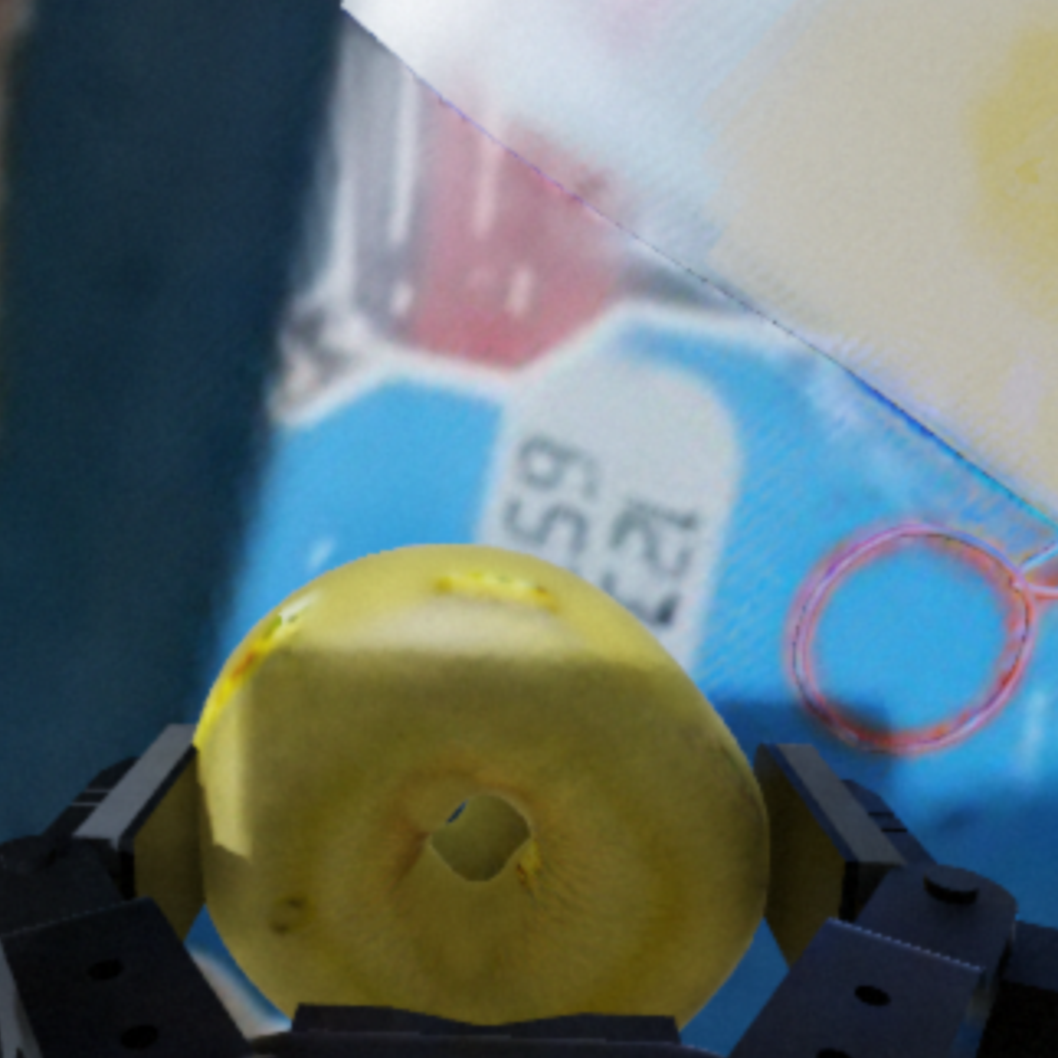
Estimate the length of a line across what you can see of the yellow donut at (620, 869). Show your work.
True size ≈ 7.2 cm
Opposite edges: (200, 775), (762, 793)
Apparent size = √((762 - 200)² + (793 - 775)²) = 562 px
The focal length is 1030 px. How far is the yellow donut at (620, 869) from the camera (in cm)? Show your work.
Depth = focal length × true size / apparent size = 1030 × 7.2 / 562 = 13.2 cm
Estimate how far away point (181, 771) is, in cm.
12.7
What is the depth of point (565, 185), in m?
0.169
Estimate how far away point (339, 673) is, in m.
0.125
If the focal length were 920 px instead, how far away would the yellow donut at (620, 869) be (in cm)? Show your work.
Depth = focal length × true size / apparent size = 920 × 7.2 / 562 = 11.8 cm
